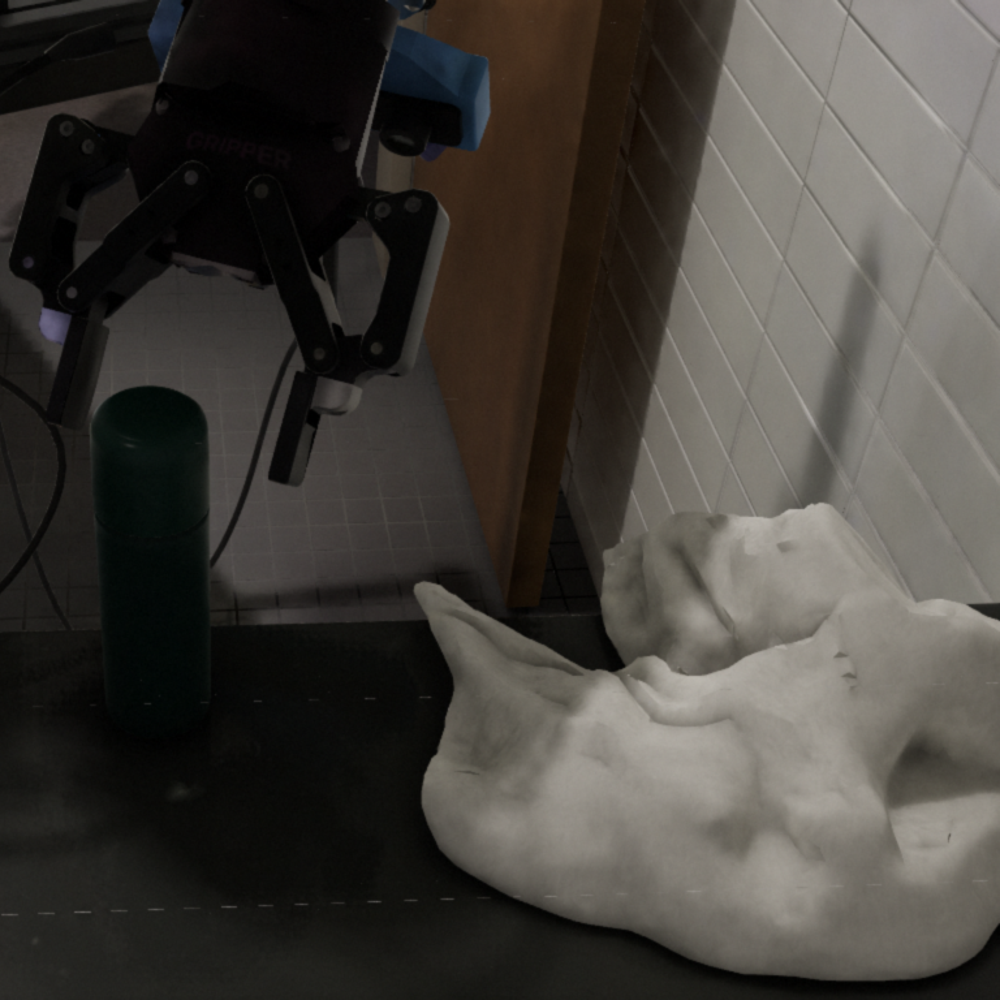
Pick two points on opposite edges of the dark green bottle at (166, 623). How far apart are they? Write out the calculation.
True size ~ 3.8 cm
Opposite edges: (100, 625), (209, 622)
Size in the image = sqrt((209 - 100)**2 + (625 - 622)**2) = 109 px
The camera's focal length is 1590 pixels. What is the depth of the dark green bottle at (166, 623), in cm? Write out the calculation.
Depth = focal length * true size / size in the image = 1590 * 3.8 / 109 = 55.4 cm
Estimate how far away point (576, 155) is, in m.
1.567
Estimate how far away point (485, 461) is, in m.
2.032
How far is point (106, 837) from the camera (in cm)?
54.2
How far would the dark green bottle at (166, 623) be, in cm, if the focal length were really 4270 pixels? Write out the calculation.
Depth = focal length * true size / size in the image = 4270 * 3.8 / 109 = 148.9 cm
